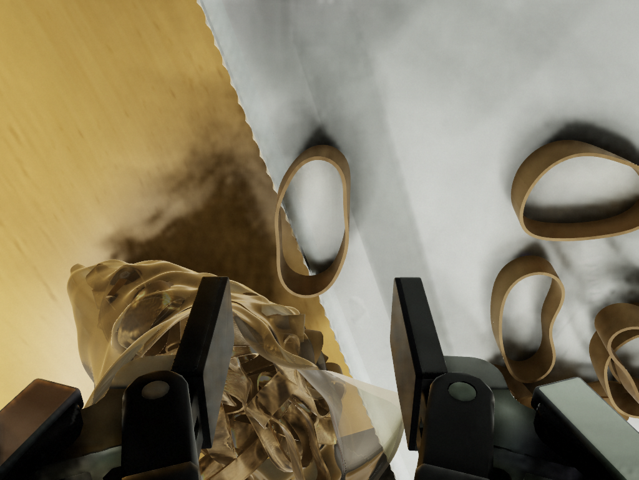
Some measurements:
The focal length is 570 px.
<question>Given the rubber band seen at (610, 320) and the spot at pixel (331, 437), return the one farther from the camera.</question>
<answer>spot at pixel (331, 437)</answer>
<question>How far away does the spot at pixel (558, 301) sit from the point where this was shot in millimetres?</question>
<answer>211</answer>
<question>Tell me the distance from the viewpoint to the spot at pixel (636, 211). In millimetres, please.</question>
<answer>200</answer>
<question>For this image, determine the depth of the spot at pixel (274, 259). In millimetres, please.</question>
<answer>394</answer>
